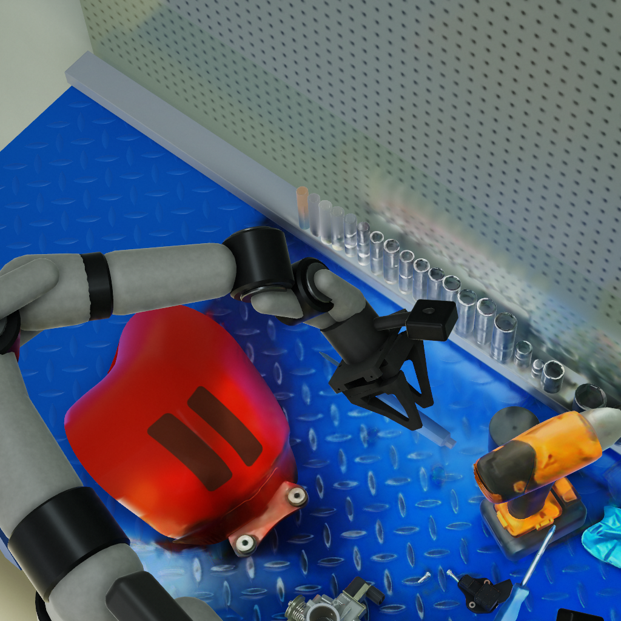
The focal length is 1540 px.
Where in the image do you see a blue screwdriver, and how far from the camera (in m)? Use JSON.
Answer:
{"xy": [516, 598], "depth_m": 1.527}

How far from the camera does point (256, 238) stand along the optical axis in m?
1.48

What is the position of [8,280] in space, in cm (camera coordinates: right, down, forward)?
(-27.2, -2.7, 138.5)

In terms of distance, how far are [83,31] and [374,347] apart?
2.663 ft

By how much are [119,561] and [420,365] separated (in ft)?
1.47

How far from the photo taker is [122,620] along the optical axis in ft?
4.02

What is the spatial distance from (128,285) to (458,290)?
52.3 centimetres

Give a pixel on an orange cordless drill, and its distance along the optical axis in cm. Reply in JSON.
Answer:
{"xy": [537, 479], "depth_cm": 159.8}

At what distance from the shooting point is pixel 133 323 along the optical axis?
1868mm

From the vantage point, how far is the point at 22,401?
4.453ft

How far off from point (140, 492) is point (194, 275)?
1.177 feet

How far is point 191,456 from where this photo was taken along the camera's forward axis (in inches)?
66.35

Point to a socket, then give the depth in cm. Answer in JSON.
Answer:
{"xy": [524, 347], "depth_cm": 184.5}

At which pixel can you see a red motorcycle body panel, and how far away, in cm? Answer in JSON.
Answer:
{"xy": [224, 472], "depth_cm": 169.4}

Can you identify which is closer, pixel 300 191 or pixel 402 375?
pixel 402 375

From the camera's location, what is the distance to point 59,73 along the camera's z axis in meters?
2.32

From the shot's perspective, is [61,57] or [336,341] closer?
[336,341]

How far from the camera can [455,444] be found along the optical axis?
72.57 inches

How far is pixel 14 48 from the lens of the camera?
237.1 centimetres

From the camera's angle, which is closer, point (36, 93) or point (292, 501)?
point (292, 501)

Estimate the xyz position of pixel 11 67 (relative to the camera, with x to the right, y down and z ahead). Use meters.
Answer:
(-0.473, -0.384, 2.439)
